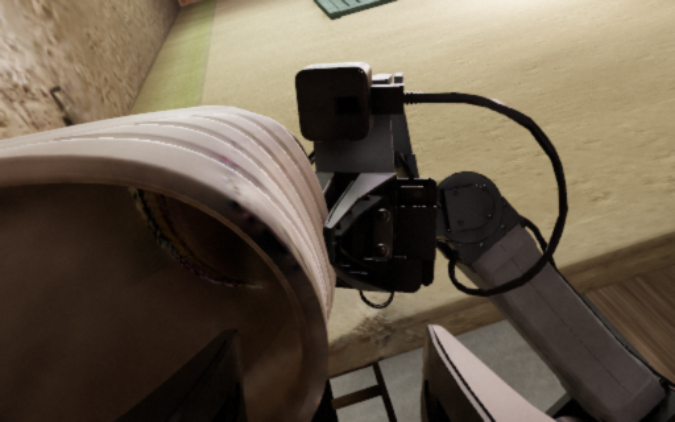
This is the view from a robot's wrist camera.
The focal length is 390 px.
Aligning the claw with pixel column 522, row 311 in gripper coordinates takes 15.3 cm right and 13.6 cm down.
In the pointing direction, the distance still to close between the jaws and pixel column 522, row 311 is 17.3 cm.
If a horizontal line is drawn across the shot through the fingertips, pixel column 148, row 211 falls above it.
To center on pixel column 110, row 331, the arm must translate left.
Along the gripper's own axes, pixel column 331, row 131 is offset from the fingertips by 0.1 cm right, 1.5 cm up and 15.7 cm forward.
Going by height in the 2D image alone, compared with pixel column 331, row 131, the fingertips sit lower.
